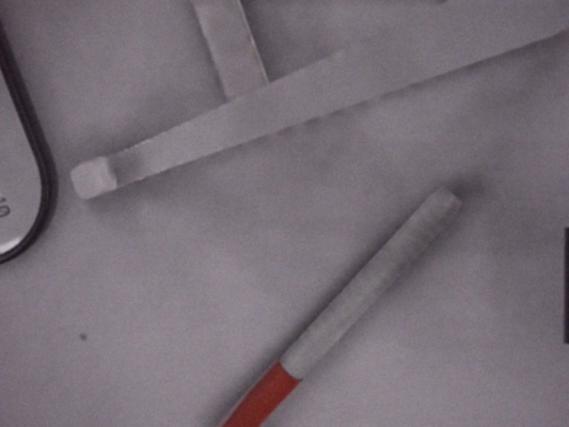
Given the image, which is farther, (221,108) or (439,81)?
(439,81)

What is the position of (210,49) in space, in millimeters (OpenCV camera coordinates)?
(-24, -52, 231)

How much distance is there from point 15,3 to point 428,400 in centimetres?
19.7

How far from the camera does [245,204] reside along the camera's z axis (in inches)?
9.75

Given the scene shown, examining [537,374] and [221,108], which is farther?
[537,374]

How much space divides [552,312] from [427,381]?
49 millimetres

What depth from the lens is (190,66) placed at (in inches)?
9.53

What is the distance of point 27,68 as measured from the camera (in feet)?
0.82

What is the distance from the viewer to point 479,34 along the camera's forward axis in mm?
104

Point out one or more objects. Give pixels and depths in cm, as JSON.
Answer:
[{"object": "white stand", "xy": [401, 46], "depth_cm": 11.8}, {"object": "red capped white marker", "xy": [329, 325], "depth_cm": 23.9}]

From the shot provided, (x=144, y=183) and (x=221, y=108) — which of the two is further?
(x=144, y=183)

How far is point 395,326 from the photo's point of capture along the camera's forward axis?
248mm

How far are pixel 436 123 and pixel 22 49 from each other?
0.14 metres

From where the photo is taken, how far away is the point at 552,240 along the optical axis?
23.7cm

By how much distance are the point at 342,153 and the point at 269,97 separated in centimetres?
9.0

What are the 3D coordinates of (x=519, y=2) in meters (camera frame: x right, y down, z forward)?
(0.032, -0.029, 0.097)

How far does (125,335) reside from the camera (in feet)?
0.86

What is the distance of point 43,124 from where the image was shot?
0.825 ft
